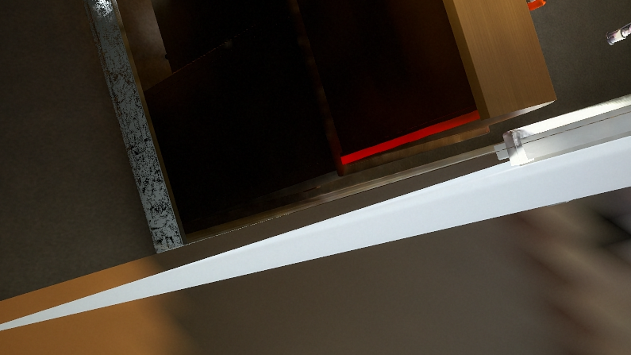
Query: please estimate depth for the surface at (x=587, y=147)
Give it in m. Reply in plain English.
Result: From where the picture was taken, the surface at (x=587, y=147) is about 2.08 m away.
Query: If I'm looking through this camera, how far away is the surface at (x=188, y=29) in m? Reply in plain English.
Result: Measured from the camera, the surface at (x=188, y=29) is 2.22 m away.
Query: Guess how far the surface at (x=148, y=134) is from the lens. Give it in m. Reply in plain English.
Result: The distance from the camera to the surface at (x=148, y=134) is 2.32 m.
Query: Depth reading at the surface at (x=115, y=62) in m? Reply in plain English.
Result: The distance from the camera to the surface at (x=115, y=62) is 2.36 m.
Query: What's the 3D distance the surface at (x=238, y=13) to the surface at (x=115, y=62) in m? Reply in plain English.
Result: From the surface at (x=238, y=13) to the surface at (x=115, y=62) it is 0.46 m.
